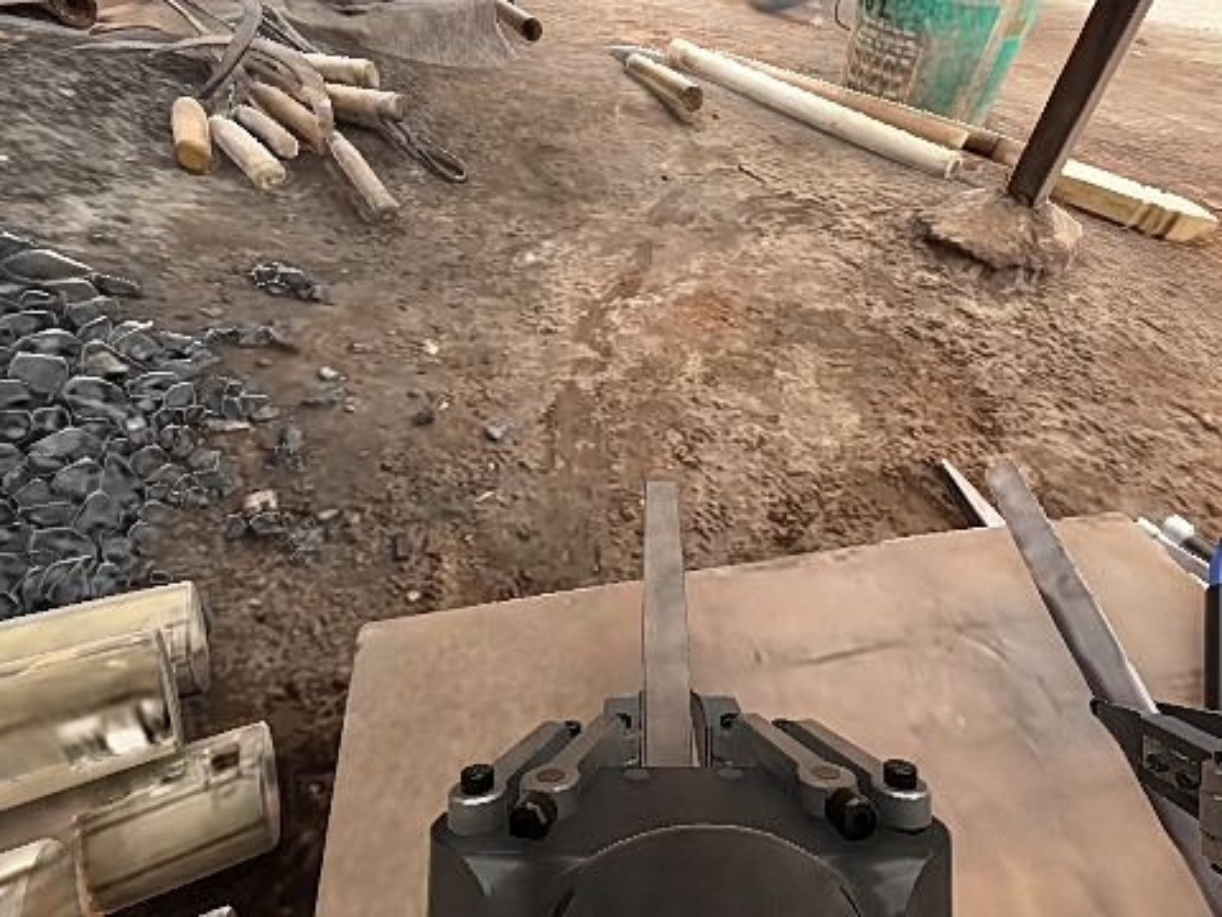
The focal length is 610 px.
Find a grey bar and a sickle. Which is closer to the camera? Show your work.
Grey bar: pixel (663, 727), depth ~ 20.3 cm
Sickle: pixel (393, 105), depth ~ 78.3 cm
Compare the depths: 20.3 < 78.3
Closer to the camera: grey bar
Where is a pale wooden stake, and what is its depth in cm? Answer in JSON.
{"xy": [1113, 202], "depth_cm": 90.4}
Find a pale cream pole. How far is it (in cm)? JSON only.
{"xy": [703, 59], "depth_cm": 128.9}
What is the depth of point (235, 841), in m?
0.288
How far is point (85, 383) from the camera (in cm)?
45.2
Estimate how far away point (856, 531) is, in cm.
49.9
